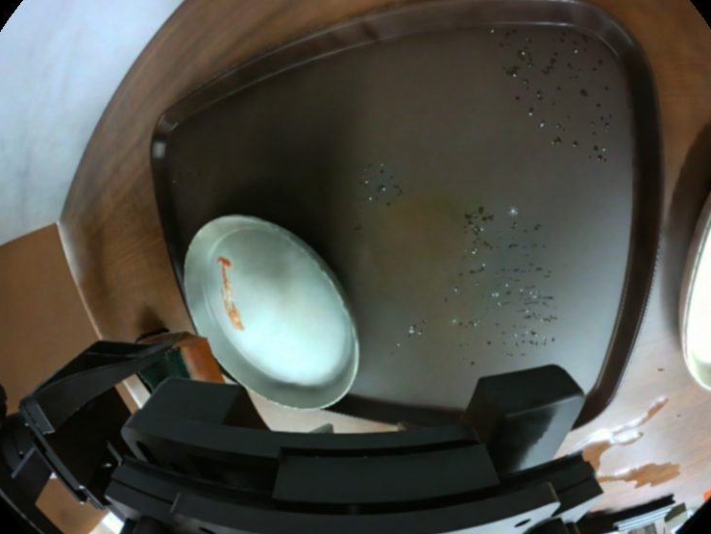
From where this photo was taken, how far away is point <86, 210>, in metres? Roughly 0.389 metres.
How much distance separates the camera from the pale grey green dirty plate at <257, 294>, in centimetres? Roughly 24.4 centimetres from the viewpoint.
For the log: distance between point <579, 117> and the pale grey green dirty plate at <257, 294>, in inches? About 10.6 inches.
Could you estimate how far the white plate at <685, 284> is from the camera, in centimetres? Close to 9.9 centimetres.
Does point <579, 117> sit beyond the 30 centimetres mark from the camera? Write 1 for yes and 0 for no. 0
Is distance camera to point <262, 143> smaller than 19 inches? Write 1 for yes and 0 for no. 1
